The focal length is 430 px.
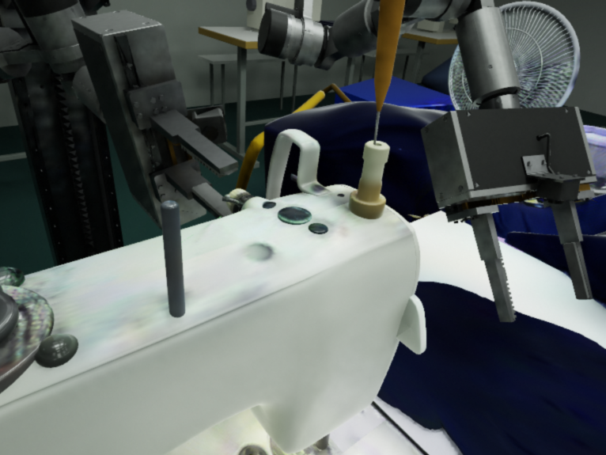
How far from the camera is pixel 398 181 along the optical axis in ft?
2.53

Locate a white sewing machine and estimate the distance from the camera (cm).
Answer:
(158, 339), 14.9 cm

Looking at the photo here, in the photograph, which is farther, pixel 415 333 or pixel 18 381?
pixel 415 333

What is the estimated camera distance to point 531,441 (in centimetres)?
35.8

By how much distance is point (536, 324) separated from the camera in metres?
0.49

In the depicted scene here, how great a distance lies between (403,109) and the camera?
864 millimetres

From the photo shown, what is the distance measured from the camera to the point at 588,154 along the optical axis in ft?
1.36

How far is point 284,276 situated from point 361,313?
52mm

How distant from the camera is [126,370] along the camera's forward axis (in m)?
0.14

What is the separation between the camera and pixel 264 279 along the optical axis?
0.588 ft

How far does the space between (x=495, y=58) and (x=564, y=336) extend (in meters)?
0.31

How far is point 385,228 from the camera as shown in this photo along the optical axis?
8.83 inches

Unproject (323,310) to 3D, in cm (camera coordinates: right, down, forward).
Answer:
(1.0, 3.8, 19.6)

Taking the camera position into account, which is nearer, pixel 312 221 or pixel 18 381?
pixel 18 381

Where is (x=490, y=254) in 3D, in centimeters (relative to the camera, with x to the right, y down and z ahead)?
(16.4, 2.4, 37.5)

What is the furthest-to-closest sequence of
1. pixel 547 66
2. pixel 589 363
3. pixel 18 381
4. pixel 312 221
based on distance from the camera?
pixel 547 66
pixel 589 363
pixel 312 221
pixel 18 381

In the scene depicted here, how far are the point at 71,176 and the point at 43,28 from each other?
20.45 inches

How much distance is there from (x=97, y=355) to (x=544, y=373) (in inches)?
17.10
